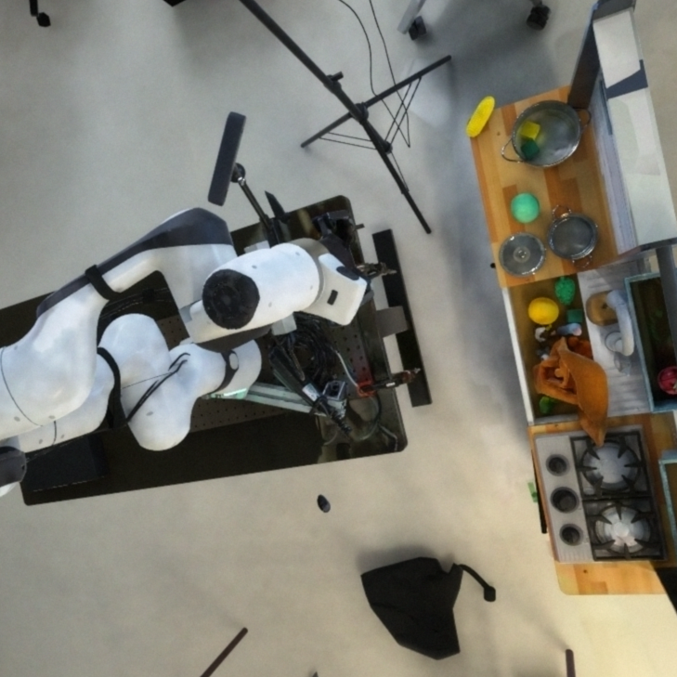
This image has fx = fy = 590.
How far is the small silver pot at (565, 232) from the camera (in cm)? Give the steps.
Physical span: about 10.0 cm
Edges: (566, 259), (578, 212)
Span in pixels = sqrt((578 - 566)^2 + (259 - 212)^2) = 49 px
Depth = focal length * physical span / span in pixels = 590 * 10.0 / 49 = 120.4 cm
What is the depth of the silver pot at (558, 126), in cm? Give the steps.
Physical span: about 13.5 cm
Edges: (516, 120), (574, 148)
Span in pixels = sqrt((574 - 516)^2 + (148 - 120)^2) = 64 px
Depth = focal length * physical span / span in pixels = 590 * 13.5 / 64 = 124.5 cm
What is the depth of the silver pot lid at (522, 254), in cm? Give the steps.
Physical span: about 9.9 cm
Edges: (522, 232), (522, 276)
Span in pixels = 276 - 232 = 44 px
Depth = focal length * physical span / span in pixels = 590 * 9.9 / 44 = 132.8 cm
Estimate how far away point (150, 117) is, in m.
2.35
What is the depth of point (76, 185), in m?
2.51
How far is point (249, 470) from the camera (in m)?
1.49
